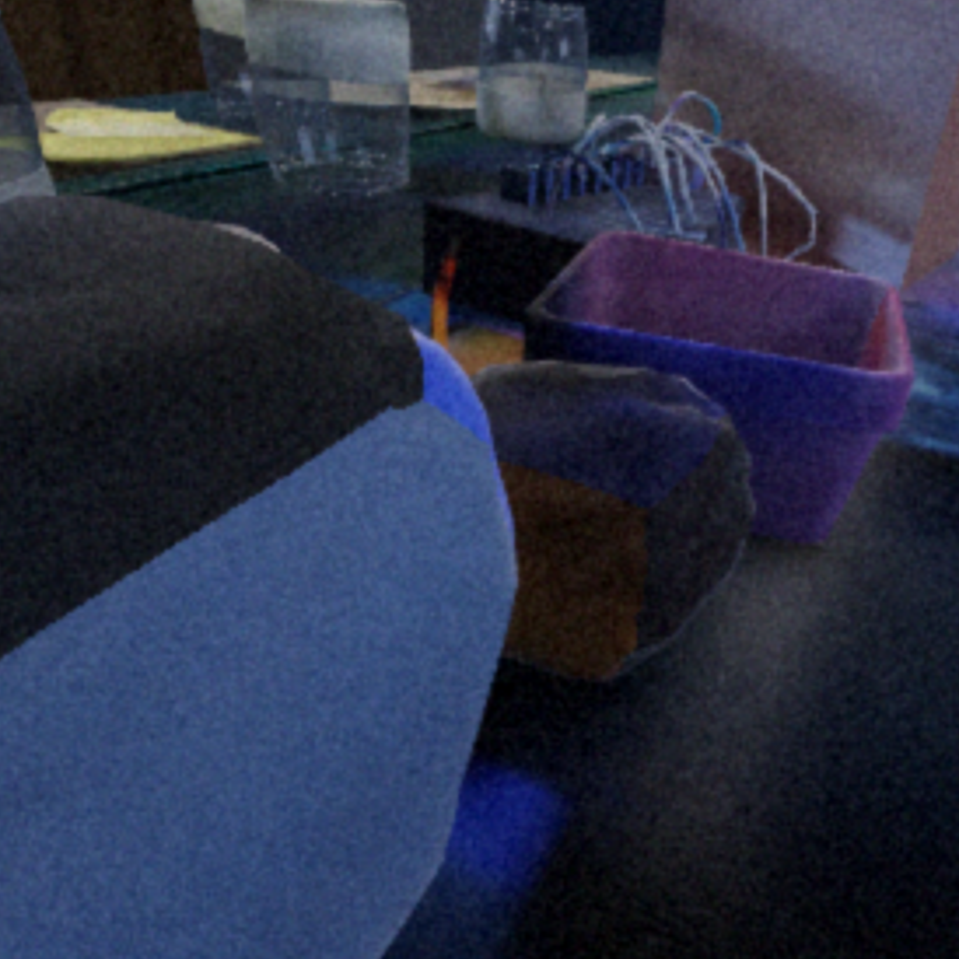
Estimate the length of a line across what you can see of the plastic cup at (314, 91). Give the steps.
True size ≈ 15.5 cm
Edge pixels: (252, 91), (409, 91)
Size in pixels = 409 − 252 = 157 px
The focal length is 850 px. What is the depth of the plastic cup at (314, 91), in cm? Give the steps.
Depth = focal length × true size ÷ size in pixels = 850 × 15.5 ÷ 157 = 83.9 cm
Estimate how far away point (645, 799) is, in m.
0.269
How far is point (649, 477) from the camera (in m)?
0.264
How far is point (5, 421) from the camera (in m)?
0.095
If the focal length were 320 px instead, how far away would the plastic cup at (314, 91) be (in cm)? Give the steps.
Depth = focal length × true size ÷ size in pixels = 320 × 15.5 ÷ 157 = 31.6 cm
